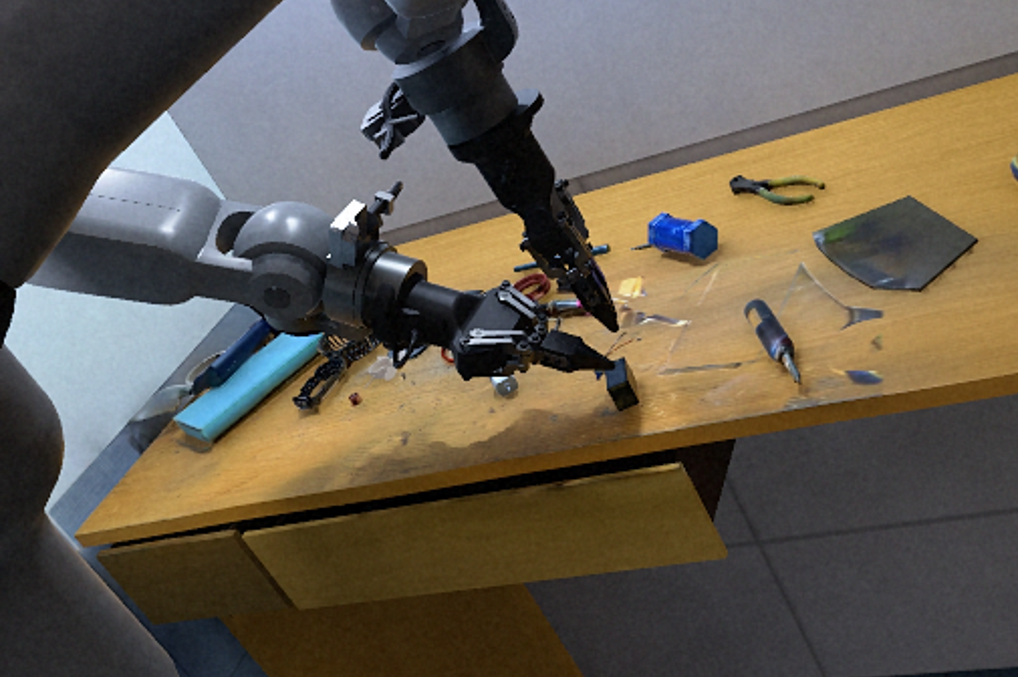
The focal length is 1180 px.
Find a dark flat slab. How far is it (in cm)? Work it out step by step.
Position in the image: (908, 230)
Edge pixels: (842, 270), (959, 226)
Size in the image = √((959 - 842)² + (270 - 226)²) = 125 px
True size ≈ 10.1 cm
Depth = focal length × true size / size in the image = 1180 × 10.1 / 125 = 95.3 cm
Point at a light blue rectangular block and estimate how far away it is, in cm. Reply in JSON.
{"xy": [263, 383], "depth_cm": 124.8}
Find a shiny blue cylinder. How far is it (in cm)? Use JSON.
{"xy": [672, 232], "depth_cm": 112.1}
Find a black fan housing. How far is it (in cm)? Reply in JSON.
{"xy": [329, 369], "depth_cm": 122.1}
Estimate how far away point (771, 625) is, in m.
1.748
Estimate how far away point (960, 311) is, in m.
0.877
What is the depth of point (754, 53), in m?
1.219
